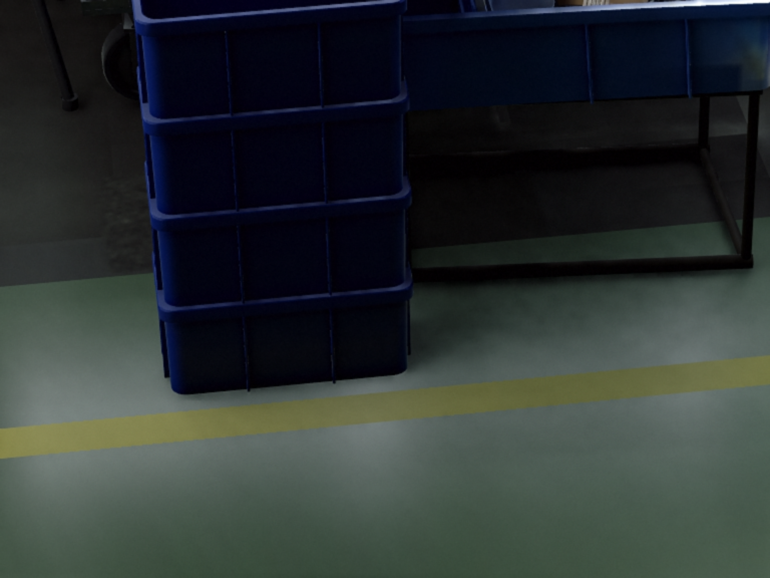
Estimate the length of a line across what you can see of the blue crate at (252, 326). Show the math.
Real size ≈ 35.6 cm
Edge pixels: (159, 322), (409, 335)
Apparent size = √((409 − 159)² + (335 − 322)²) = 250 px
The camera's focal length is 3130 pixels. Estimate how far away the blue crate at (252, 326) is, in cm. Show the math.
Depth = focal length × real size / apparent size = 3130 × 35.6 / 250 = 445.7 cm
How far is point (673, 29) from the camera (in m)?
4.392
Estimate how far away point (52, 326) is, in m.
4.592
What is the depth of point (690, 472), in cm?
428.0
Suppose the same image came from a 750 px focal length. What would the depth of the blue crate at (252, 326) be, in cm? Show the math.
Depth = focal length × real size / apparent size = 750 × 35.6 / 250 = 106.8 cm
